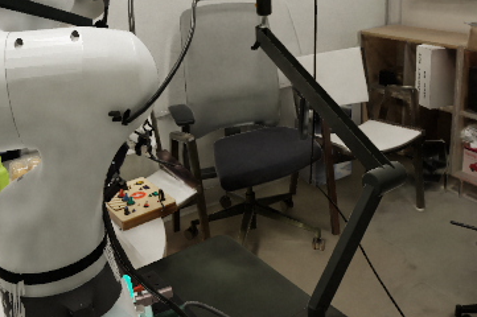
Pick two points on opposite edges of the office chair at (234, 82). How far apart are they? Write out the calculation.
Real size ≈ 110.8 cm
Edge pixels: (225, 2), (253, 229)
Size in pixels = √((253 − 225)² + (229 − 2)²) = 229 px
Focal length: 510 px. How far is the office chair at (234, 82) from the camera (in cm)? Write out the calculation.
Distance = focal length × real size / size in pixels = 510 × 110.8 / 229 = 246.8 cm
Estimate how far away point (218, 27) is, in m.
2.43
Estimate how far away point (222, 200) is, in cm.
279.8
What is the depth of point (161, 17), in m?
2.42
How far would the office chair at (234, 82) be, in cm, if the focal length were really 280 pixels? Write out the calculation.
Distance = focal length × real size / size in pixels = 280 × 110.8 / 229 = 135.5 cm
